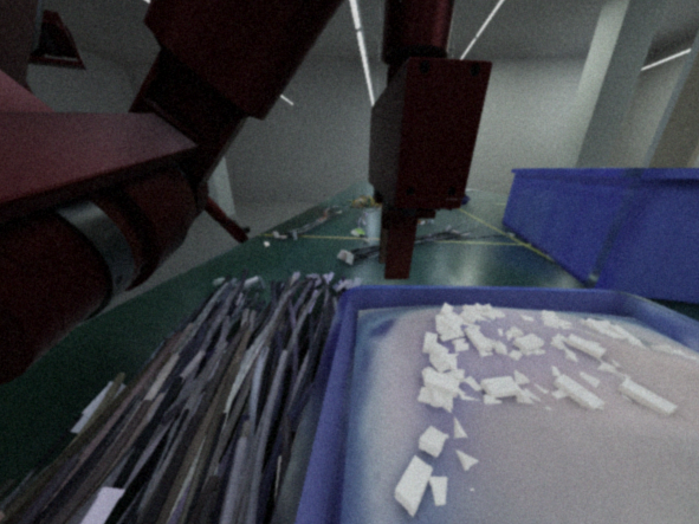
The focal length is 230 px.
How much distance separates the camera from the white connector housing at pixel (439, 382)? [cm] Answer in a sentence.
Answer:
The depth at the white connector housing at pixel (439, 382) is 14 cm.
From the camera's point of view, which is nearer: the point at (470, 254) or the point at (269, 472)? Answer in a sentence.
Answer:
Of the point at (269, 472) and the point at (470, 254), the one nearer the lens is the point at (269, 472).
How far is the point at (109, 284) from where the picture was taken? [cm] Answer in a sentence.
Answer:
Seen from the camera, the point at (109, 284) lies at a depth of 10 cm.
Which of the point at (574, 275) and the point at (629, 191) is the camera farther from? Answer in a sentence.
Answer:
In this photo, of the point at (574, 275) and the point at (629, 191), the more distant one is the point at (574, 275).
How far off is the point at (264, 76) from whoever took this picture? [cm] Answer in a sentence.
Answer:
The distance from the camera to the point at (264, 76) is 12 cm.
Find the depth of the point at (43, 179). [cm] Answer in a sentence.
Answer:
From the viewpoint of this photo, the point at (43, 179) is 7 cm away.
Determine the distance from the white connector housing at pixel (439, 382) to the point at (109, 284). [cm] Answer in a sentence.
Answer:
The vector from the white connector housing at pixel (439, 382) to the point at (109, 284) has a length of 17 cm.
